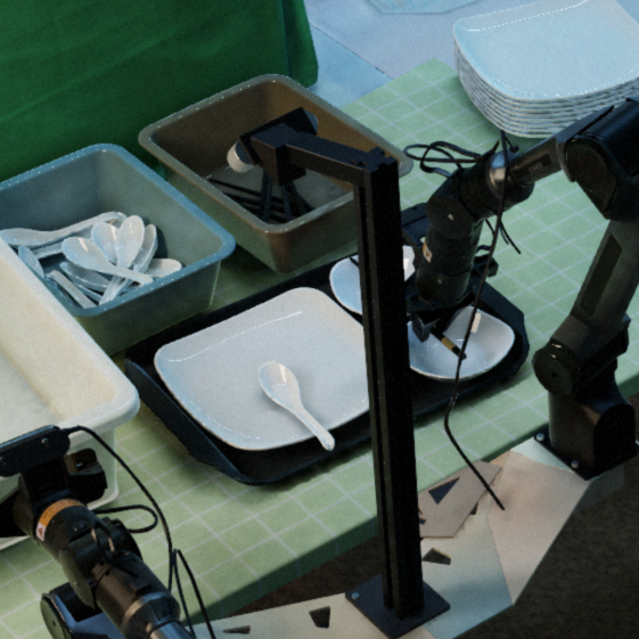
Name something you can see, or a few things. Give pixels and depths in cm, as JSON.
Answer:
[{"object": "plate", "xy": [562, 41], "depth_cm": 313.7}]

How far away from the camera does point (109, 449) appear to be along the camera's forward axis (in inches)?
90.45

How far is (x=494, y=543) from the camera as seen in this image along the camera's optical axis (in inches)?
97.40

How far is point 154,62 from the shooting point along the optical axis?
9.783 feet

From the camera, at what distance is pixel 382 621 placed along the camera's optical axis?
2388 mm

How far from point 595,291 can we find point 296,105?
0.734 m

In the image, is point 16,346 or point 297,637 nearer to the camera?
point 297,637

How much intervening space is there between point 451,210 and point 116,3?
63.0 centimetres

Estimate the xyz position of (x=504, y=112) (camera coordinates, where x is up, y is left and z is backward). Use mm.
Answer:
(265, -236, -3030)

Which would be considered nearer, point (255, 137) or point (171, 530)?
point (255, 137)

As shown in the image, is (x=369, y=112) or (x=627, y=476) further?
(x=627, y=476)

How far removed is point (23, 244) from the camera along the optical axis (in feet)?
9.539

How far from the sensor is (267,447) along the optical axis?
256.4cm

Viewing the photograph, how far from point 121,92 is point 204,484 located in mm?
627

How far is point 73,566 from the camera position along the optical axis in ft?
7.106

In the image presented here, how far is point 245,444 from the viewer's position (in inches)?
101.79

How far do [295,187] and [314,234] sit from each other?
0.152 metres

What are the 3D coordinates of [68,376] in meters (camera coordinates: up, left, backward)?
(-0.062, 0.275, -2.599)
